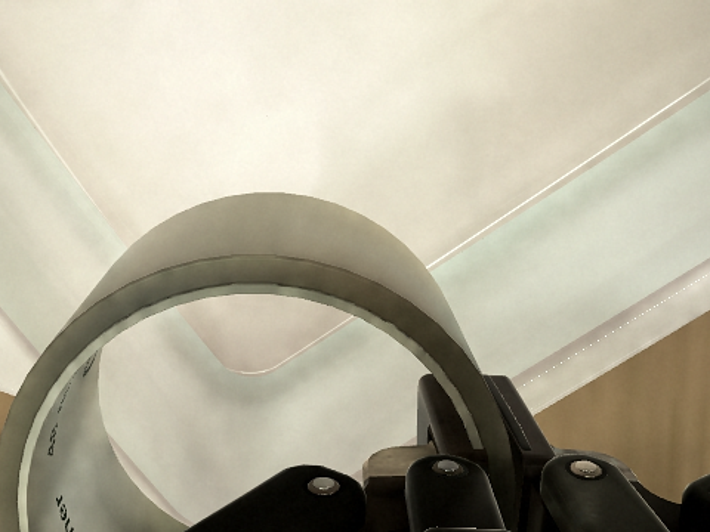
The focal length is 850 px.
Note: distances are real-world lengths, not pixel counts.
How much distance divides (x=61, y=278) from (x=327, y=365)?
11.0cm

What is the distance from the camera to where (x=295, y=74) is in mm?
318

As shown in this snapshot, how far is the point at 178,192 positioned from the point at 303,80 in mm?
65

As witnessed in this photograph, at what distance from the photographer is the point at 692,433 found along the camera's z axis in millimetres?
369

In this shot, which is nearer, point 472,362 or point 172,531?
point 472,362

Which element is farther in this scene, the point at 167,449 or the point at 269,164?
the point at 269,164

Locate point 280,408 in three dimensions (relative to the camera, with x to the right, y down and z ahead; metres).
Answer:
(-0.029, 0.056, 0.331)

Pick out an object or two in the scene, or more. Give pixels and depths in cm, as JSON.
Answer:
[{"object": "grey tape roll", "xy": [335, 251], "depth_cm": 13.5}]

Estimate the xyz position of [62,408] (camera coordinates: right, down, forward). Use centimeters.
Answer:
(-5.2, 2.5, 14.9)

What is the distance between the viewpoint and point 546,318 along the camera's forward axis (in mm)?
272

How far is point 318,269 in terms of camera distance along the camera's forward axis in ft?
0.41

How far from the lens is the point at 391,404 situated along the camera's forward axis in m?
0.28

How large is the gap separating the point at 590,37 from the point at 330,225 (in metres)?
0.21

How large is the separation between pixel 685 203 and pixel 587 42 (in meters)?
0.08

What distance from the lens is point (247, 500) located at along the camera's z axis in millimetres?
113

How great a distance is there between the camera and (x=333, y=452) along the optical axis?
0.28 m

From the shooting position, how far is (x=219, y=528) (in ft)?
0.35
